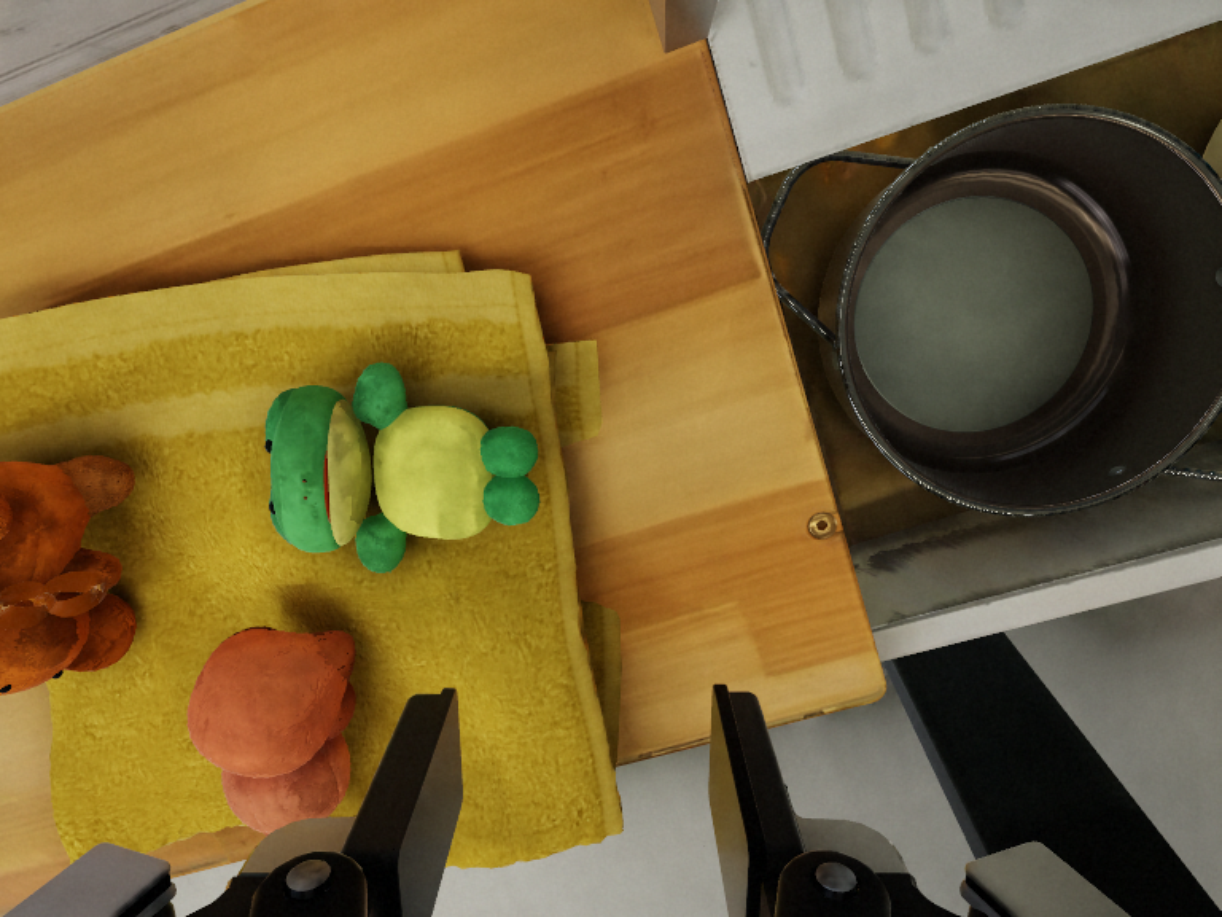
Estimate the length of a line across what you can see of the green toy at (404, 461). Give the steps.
Actual size ≈ 6.5 cm
Edge pixels: (269, 502), (518, 427)
Size in pixels = √((518 - 269)² + (502 - 427)²) = 260 px
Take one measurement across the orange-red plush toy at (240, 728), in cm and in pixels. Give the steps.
Actual size ≈ 4.0 cm
Edge pixels: (186, 725), (341, 735)
Size in pixels = √((341 - 186)² + (735 - 725)²) = 155 px
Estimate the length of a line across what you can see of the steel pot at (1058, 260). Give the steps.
Actual size ≈ 12.2 cm
Edge pixels: (973, 123), (1055, 515)
Size in pixels = √((1055 - 973)² + (515 - 123)²) = 400 px
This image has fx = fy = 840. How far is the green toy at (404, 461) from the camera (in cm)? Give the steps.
Distance = focal length × actual size / size in pixels = 840 × 6.5 / 260 = 21.0 cm
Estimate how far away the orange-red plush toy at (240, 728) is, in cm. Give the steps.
Distance = focal length × actual size / size in pixels = 840 × 4.0 / 155 = 21.7 cm
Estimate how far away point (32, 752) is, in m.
0.294
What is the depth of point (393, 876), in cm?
9.9
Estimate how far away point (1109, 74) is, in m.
0.299
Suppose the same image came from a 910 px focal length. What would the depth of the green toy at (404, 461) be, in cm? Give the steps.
Distance = focal length × actual size / size in pixels = 910 × 6.5 / 260 = 22.8 cm
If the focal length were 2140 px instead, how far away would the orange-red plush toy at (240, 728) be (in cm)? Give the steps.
Distance = focal length × actual size / size in pixels = 2140 × 4.0 / 155 = 55.2 cm
